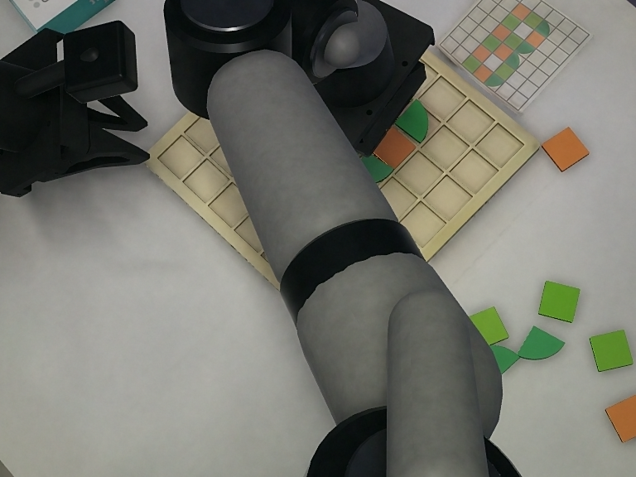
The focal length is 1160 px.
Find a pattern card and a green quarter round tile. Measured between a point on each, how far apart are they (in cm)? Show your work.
Pattern card: at (502, 55), depth ≈ 92.5 cm
Green quarter round tile: at (418, 126), depth ≈ 90.4 cm
Difference across the image ≈ 9.0 cm
Depth difference = 92.5 - 90.4 = 2.1 cm
Distance = √(difference across the image² + depth difference²) = √(9.0² + 2.1²) = 9.2 cm
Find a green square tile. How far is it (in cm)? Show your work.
Pixel: (617, 350)
Edges: (607, 333), (615, 368)
Apparent size = √((615 - 607)² + (368 - 333)²) = 36 px
Actual size ≈ 2.6 cm
Distance from the camera = focal length × actual size / apparent size = 1160 × 2.6 / 36 = 83.8 cm
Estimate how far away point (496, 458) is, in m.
0.432
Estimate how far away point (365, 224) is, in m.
0.495
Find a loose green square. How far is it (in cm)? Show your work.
Pixel: (551, 304)
Edges: (541, 297), (576, 306)
Apparent size = √((576 - 541)² + (306 - 297)²) = 36 px
Actual size ≈ 2.6 cm
Distance from the camera = focal length × actual size / apparent size = 1160 × 2.6 / 36 = 83.8 cm
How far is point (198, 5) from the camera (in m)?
0.573
